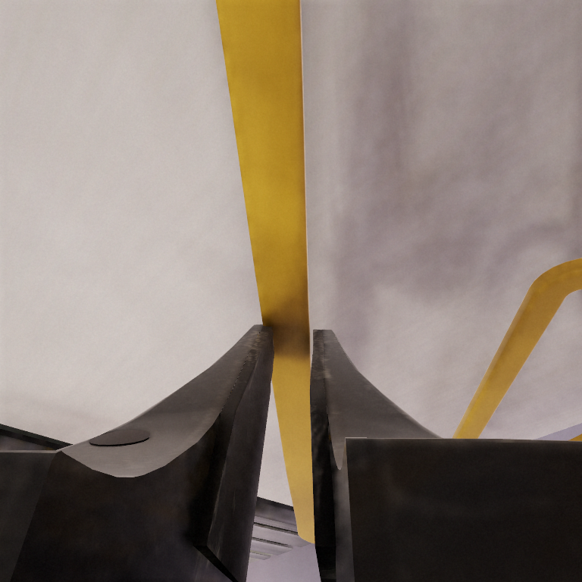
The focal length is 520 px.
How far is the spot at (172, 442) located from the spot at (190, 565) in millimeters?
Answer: 16 millimeters
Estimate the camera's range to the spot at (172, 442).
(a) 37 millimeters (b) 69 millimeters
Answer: b
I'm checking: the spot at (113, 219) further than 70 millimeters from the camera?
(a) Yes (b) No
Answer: a
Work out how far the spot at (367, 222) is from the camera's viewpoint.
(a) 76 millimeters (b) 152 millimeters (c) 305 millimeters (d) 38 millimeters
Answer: b
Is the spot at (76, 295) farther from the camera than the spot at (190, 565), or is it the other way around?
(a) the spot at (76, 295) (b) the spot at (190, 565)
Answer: a
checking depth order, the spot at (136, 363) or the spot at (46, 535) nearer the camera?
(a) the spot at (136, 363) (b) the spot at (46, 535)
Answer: b
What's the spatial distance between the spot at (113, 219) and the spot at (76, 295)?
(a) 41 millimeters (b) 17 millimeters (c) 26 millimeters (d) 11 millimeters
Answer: a
